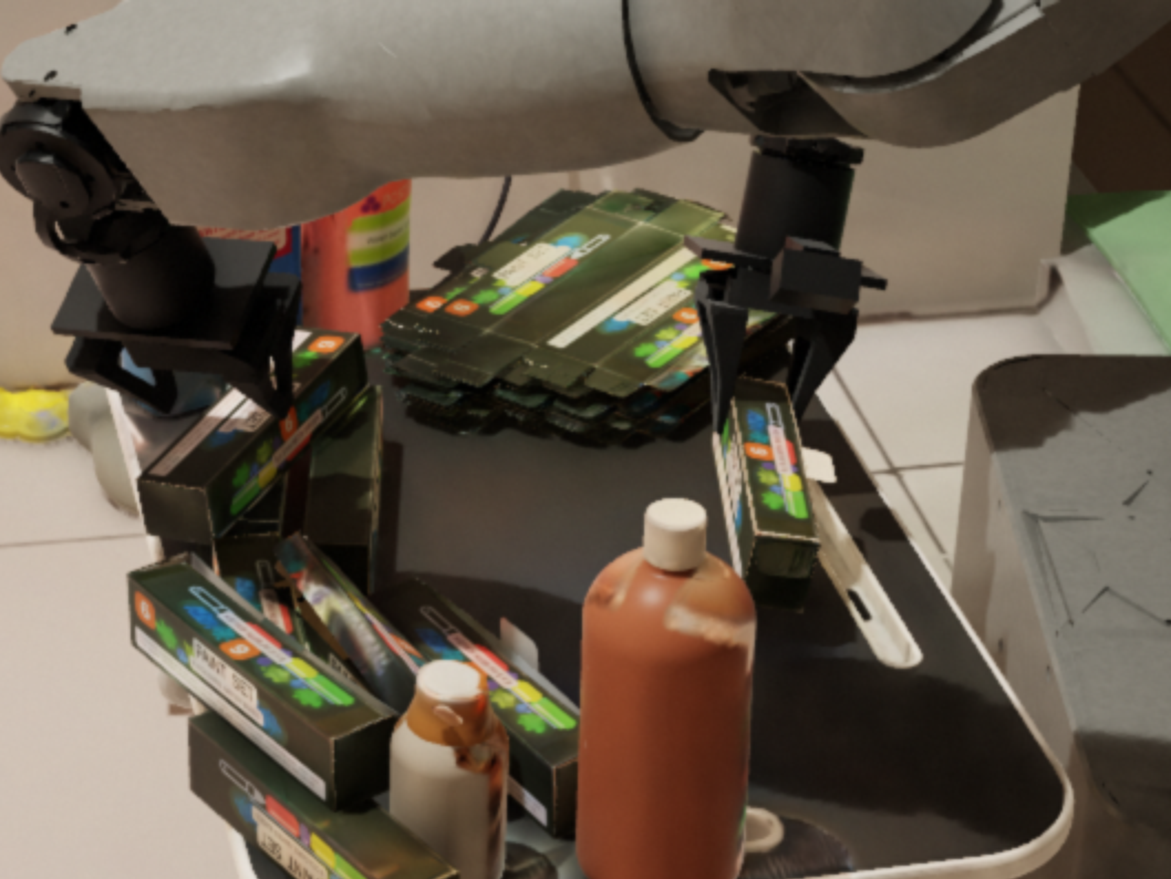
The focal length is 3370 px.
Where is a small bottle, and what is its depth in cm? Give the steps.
Pixel: (470, 784)
Opposite edges: (389, 780), (506, 780)
Size in pixels = 506 - 389 = 117 px
Physical size ≈ 5.3 cm
Depth = focal length * physical size / size in pixels = 3370 * 5.3 / 117 = 152.7 cm
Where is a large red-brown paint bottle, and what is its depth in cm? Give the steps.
Pixel: (669, 753)
Opposite edges: (580, 725), (749, 730)
Size in pixels = sqrt((749 - 580)^2 + (730 - 725)^2) = 169 px
Physical size ≈ 7.6 cm
Depth = focal length * physical size / size in pixels = 3370 * 7.6 / 169 = 151.6 cm
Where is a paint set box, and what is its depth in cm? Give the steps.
Pixel: (235, 640)
Opposite edges: (225, 721), (293, 638)
Size in pixels = sqrt((293 - 225)^2 + (721 - 638)^2) = 107 px
Physical size ≈ 5.1 cm
Depth = focal length * physical size / size in pixels = 3370 * 5.1 / 107 = 160.6 cm
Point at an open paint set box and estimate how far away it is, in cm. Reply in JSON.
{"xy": [753, 463], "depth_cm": 176.6}
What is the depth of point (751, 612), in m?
1.50
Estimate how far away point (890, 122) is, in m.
1.37
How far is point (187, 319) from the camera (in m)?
1.67
